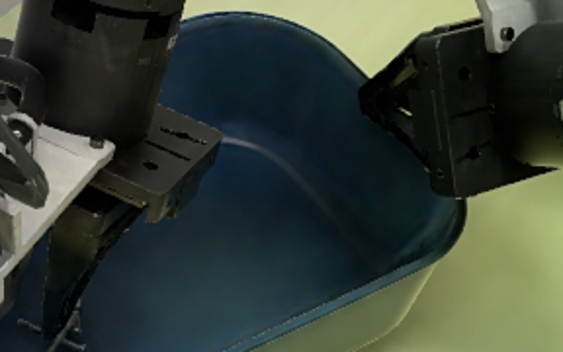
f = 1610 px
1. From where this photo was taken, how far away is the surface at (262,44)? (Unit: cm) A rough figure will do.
approx. 76 centimeters
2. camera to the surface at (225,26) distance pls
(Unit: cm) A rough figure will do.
approx. 75 centimeters
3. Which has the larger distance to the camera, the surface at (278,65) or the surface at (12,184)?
the surface at (278,65)
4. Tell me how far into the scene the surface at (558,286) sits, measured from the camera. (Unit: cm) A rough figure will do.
approx. 76 centimeters
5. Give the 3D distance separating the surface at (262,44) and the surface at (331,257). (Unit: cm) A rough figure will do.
approx. 11 centimeters
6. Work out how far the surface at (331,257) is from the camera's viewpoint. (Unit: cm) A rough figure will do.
approx. 74 centimeters
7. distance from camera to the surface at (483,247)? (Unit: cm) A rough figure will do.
approx. 77 centimeters
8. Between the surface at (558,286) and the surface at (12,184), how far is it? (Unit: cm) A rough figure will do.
approx. 34 centimeters
